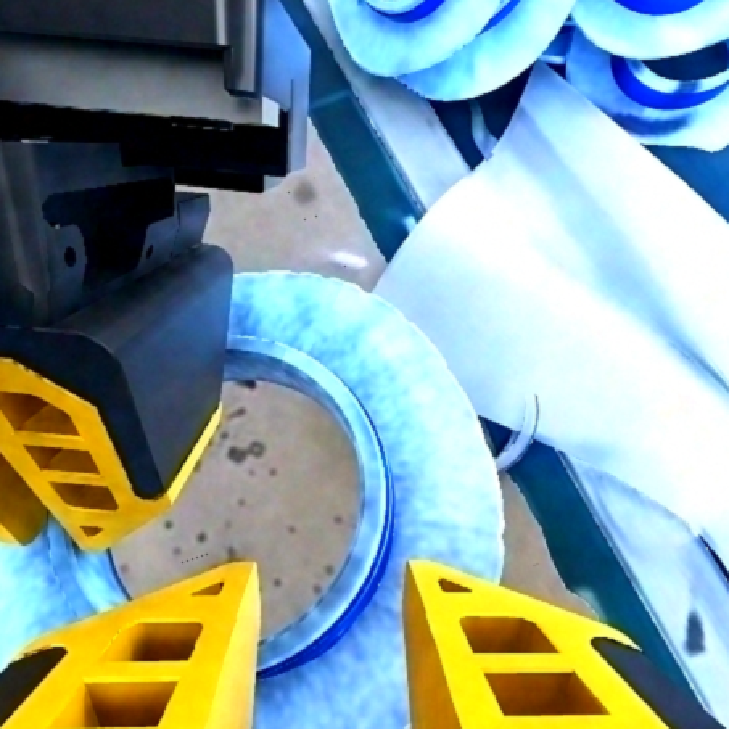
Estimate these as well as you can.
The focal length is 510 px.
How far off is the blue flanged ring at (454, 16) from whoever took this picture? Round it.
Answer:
12 inches
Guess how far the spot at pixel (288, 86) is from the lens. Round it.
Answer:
3 inches
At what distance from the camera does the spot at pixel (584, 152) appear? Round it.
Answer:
13 inches
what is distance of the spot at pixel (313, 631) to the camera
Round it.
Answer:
4 inches
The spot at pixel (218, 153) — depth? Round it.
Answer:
3 inches
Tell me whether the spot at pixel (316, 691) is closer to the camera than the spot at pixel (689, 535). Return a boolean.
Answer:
true
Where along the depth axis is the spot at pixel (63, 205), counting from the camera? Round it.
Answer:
3 inches
